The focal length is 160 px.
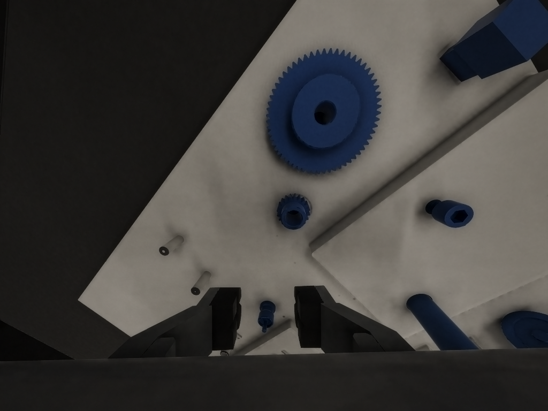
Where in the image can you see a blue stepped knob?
(265, 320)

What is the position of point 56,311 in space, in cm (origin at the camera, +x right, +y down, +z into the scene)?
(-26.5, 12.9, 19.6)

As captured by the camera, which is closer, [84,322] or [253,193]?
[253,193]

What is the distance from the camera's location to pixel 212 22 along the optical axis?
0.10 m

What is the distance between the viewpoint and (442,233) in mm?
99

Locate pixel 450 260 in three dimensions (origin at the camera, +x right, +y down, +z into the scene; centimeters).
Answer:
(11.3, 3.6, 10.4)

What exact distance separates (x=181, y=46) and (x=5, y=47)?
12.8cm

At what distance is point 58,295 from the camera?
0.19 metres

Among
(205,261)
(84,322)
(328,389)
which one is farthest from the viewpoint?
(84,322)

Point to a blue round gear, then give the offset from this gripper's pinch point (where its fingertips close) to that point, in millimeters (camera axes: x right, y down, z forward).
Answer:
(346, 92), offset (38, -102, -6)

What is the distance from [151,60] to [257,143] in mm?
86

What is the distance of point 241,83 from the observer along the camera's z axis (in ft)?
0.32

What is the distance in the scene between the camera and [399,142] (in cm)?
9.9

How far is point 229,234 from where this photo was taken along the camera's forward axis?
0.429 ft

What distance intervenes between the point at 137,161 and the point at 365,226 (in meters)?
0.17

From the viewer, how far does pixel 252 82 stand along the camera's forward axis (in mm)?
97

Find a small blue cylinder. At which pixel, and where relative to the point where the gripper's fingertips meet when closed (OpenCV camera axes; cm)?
(458, 215), offset (9.9, -4.3, 0.2)

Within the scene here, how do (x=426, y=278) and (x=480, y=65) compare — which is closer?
(x=480, y=65)

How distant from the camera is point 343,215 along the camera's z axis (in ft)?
0.38

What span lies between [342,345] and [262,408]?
0.04 meters
